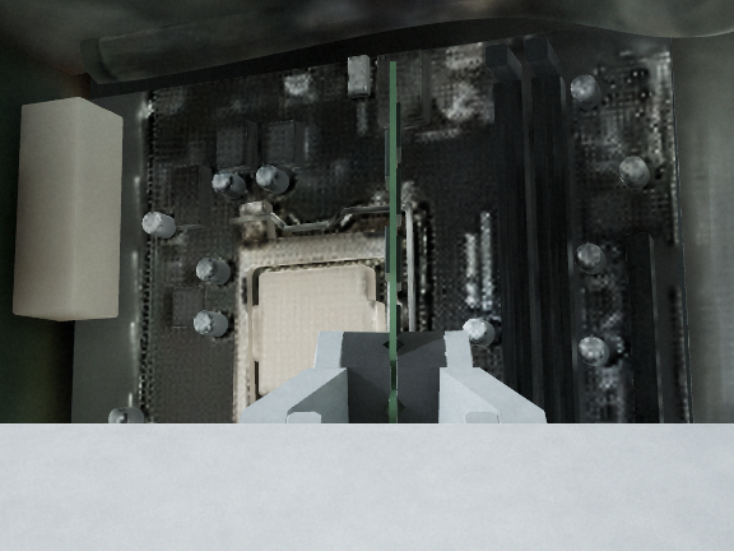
What's the z-distance of the green ram module at pixel (395, 208) from the camera? Answer in cm.

It's 20.0 cm away.

Compare the depth of the point at (344, 487) and the point at (441, 209). Which is farther?

The point at (441, 209) lies farther out.

Check whether the point at (152, 105) lies at a greater depth than the point at (426, 550).

Yes

Tell me how far into the scene the point at (709, 111) sits, measured from the camera. Answer in cm.

Its depth is about 25.1 cm.

Guess how far the point at (715, 237) is from the lens. Answer in cm.

Somewhere near 24.6 cm.

How far away from the viewer does the point at (51, 546) sit? Answer in cm.

The depth is 13.4 cm.

